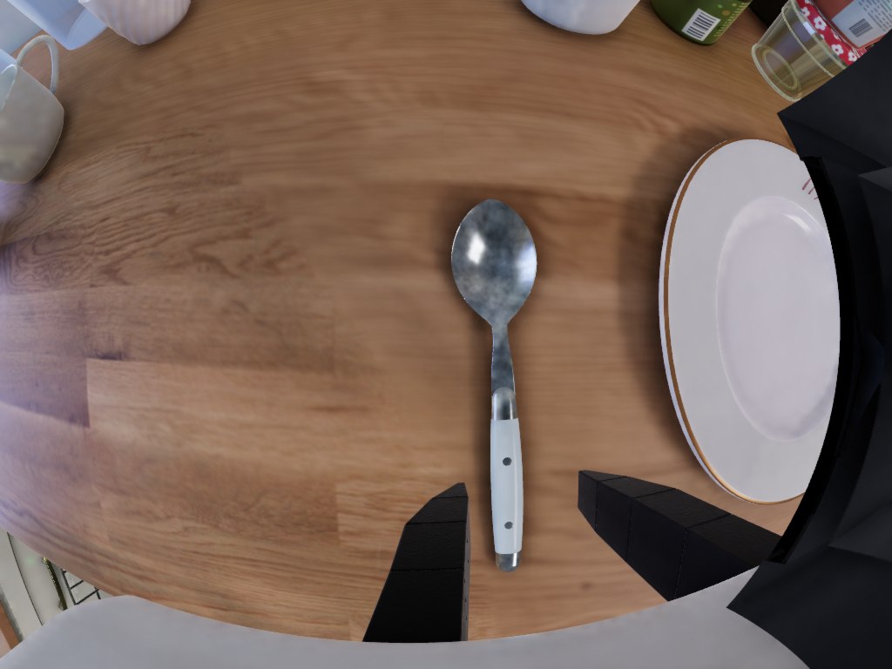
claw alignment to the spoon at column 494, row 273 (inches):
left 0, up 4
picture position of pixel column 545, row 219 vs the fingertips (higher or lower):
higher
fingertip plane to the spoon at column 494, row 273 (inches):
2
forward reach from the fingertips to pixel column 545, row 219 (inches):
2
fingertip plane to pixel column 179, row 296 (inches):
2
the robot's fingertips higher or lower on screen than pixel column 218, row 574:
higher
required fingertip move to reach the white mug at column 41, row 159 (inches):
left 15, up 9, forward 1
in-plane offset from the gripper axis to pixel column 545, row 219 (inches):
right 1, up 5
